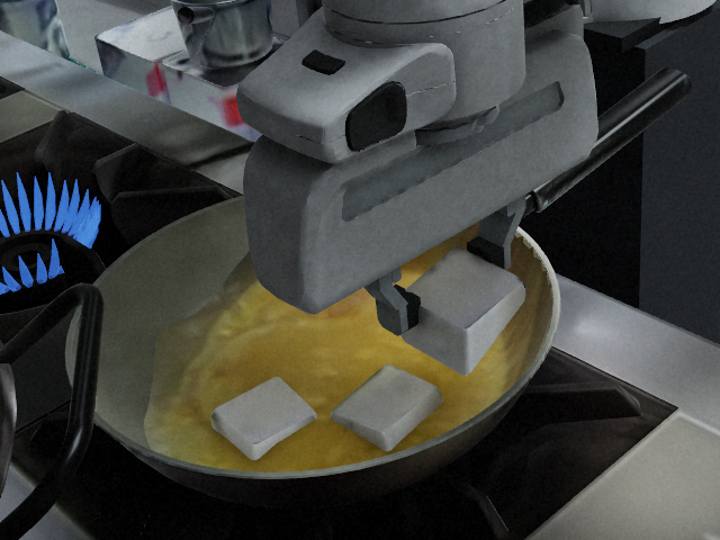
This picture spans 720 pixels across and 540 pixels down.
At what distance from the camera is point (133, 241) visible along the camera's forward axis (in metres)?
0.991

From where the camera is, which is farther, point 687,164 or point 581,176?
point 687,164

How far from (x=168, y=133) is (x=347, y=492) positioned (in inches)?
23.47

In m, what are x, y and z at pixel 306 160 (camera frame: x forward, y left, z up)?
(0.495, 0.022, 0.046)

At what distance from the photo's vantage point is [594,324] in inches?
31.17

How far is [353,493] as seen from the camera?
1.949 feet

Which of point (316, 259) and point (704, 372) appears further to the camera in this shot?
point (704, 372)

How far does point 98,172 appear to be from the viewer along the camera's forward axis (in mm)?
1026

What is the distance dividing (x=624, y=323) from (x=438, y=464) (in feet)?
0.785

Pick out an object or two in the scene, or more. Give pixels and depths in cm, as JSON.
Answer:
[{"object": "tofu block", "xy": [461, 306], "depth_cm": 57.8}]

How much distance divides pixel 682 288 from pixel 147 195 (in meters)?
0.466

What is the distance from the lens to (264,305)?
778 mm

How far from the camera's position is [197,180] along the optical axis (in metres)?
1.026

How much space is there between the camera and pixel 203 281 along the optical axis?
2.577ft

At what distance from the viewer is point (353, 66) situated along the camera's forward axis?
486mm

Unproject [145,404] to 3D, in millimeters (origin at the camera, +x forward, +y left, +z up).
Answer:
(710, 129, -81)

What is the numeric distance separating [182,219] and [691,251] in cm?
46.8

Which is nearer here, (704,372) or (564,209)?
(704,372)
